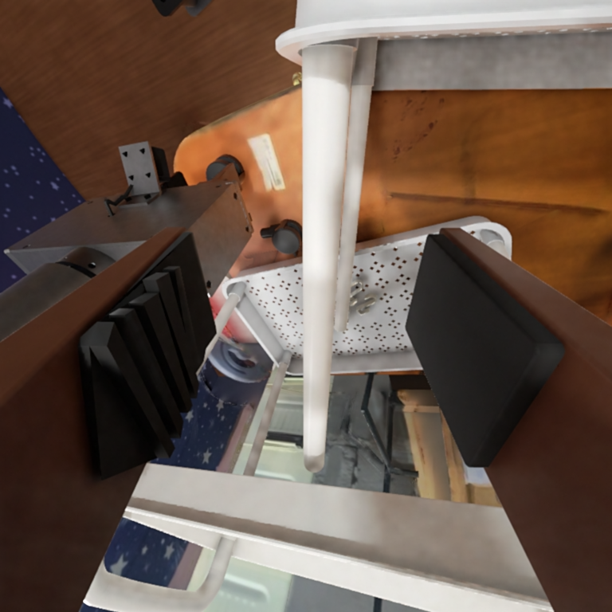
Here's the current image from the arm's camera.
The side of the gripper that the dark grey caster wheel @ (292, 233) is on is the left.
With the gripper as reference, point (355, 58) sits to the right.
To line the gripper up with point (598, 10), it needs to move 53 mm to the right.
To line the gripper up with point (560, 47), it needs to move 184 mm to the right.
For the fingertips to be even with the dark grey caster wheel @ (292, 233), the arm must advance 277 mm.
Along the tool axis, point (355, 58) sits beyond the tool tip by 225 mm.
